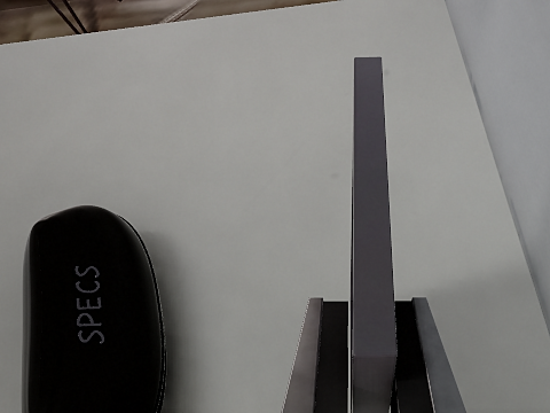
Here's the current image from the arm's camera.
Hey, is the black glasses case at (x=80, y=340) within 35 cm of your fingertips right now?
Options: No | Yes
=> Yes
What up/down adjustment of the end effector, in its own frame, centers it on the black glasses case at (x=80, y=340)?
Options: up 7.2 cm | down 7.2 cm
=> down 7.2 cm
